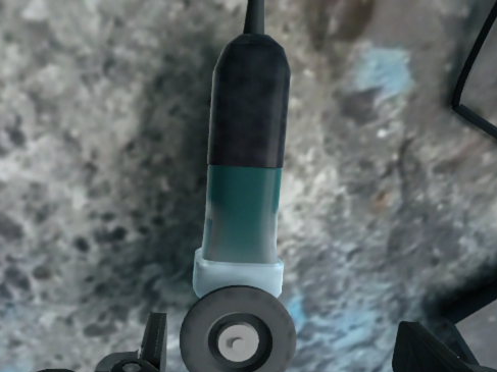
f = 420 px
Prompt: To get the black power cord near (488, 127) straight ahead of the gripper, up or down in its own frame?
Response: In the gripper's own frame, pointing straight at the black power cord near (488, 127) requires the gripper to move up.

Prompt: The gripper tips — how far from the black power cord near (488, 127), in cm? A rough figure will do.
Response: The fingertips are 26 cm from the black power cord near (488, 127).

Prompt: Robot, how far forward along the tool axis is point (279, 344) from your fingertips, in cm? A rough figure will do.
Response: About 10 cm along the axis.

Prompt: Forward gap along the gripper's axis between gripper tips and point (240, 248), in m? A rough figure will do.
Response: 0.12 m in the pointing direction.

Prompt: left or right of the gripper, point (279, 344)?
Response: Right, that's it.

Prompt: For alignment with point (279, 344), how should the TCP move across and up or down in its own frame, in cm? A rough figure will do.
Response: In the tool frame, pointing the fingers straight at point (279, 344) calls for a shift of 2 cm right and 7 cm down.

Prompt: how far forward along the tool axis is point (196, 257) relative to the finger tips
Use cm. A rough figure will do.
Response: Around 14 cm forward.

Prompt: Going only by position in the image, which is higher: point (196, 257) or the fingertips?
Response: Point (196, 257) is higher in the image.

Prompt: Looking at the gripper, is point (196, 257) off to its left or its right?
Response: The answer is left.

